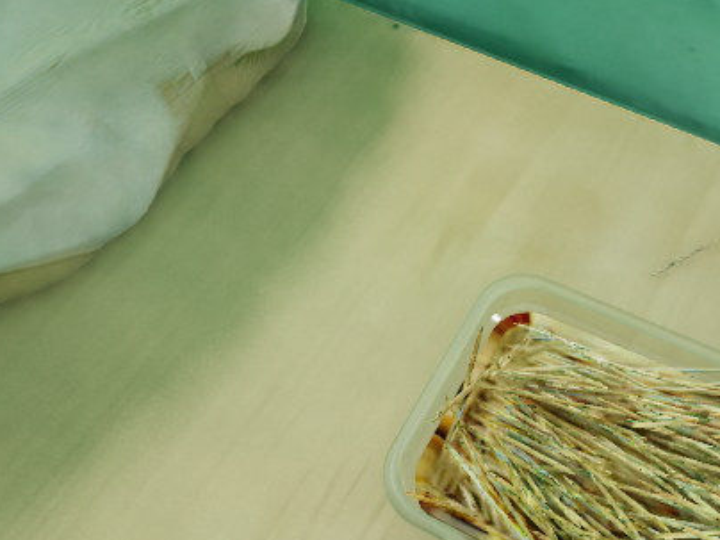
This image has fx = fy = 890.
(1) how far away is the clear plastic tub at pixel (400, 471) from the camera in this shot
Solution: ~33.7 cm.
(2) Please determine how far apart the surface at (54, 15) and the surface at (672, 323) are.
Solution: ~31.6 cm.
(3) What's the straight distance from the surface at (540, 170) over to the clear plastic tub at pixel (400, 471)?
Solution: ~22.9 cm.
